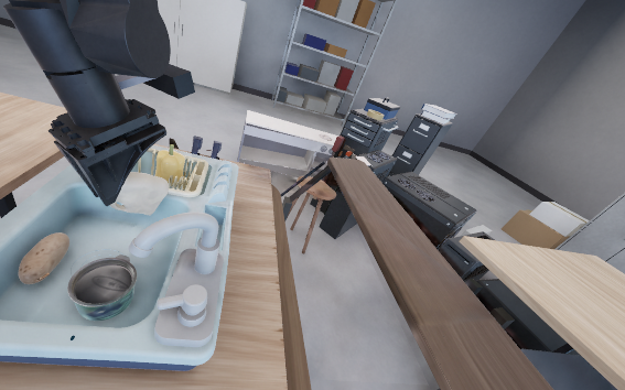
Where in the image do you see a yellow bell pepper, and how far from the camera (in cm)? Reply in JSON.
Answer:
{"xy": [173, 163], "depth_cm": 41.6}

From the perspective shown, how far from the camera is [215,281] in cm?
27.4

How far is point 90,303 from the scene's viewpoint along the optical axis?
0.232 meters

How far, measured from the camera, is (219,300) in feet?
0.886

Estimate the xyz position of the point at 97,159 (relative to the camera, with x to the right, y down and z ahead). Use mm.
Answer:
(-236, -38, 231)

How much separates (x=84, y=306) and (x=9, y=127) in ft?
2.013

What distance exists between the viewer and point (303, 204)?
1520 millimetres

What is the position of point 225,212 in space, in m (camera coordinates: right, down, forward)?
(-0.162, 0.029, 0.404)

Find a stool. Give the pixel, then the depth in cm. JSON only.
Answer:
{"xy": [326, 191], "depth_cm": 138.0}

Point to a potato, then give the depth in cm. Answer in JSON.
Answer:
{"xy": [47, 247], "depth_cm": 25.1}

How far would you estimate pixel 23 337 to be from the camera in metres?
0.170

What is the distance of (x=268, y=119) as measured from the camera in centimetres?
208.1

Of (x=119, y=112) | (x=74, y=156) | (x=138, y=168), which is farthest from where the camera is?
(x=138, y=168)

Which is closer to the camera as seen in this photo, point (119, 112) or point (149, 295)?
point (119, 112)

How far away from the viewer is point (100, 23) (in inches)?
6.52

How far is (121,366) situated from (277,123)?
78.45 inches

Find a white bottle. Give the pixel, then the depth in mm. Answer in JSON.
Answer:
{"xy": [138, 194], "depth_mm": 309}

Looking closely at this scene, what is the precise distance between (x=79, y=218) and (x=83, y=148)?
196mm

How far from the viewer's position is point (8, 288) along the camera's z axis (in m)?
0.227

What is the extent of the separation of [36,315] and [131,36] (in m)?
0.301

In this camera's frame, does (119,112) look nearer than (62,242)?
Yes

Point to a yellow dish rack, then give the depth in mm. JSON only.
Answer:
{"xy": [198, 171], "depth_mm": 485}
